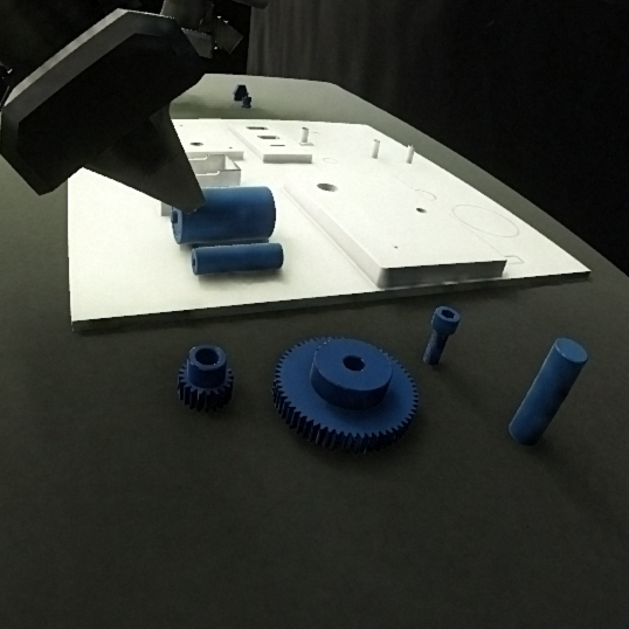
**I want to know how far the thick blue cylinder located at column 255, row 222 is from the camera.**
Around 29.6 cm.

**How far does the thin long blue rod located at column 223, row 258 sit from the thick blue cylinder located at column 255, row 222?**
Around 4.1 cm.

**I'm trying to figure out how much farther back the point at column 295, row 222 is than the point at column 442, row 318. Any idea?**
Around 11.3 cm.

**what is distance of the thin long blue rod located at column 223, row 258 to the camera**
Around 26.6 cm.

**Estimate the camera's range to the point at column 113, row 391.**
Around 19.7 cm.

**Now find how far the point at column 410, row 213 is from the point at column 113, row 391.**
Around 24.9 cm.

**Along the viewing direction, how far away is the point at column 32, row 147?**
Around 11.6 cm.

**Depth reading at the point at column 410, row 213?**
Around 36.3 cm.

